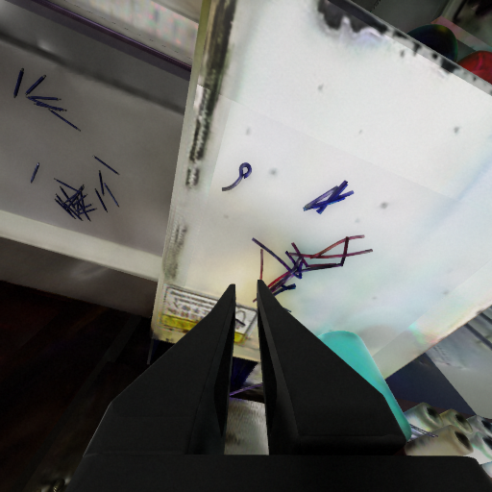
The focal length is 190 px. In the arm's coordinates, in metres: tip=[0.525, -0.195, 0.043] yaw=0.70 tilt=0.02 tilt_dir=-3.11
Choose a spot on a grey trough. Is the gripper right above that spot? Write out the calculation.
Grey trough: pixel (59, 269)
Going straight down, the gripper lands at: (246, 262)
Gap right in the picture ~ -0.187 m
Gap up in the picture ~ -0.033 m
Picture right, in the arm's axes = (cos(yaw), sin(yaw)) = (cos(0.70), sin(0.70)) = (0.765, 0.644)
Picture up, in the arm's axes = (-sin(yaw), cos(yaw)) = (-0.644, 0.765)
Move = gap right * picture right + gap up * picture up = -0.187 * (0.765, 0.644) + (-0.033) * (-0.644, 0.765) = (-0.122, -0.146) m
Target = tip + move = (0.525, -0.195) + (-0.122, -0.146) = (0.403, -0.341) m
Distance to move = sqrt((-0.122)**2 + (-0.146)**2) = 0.190 m
Lined up (within 0.02 m)? 0.190 >= 0.02, so no
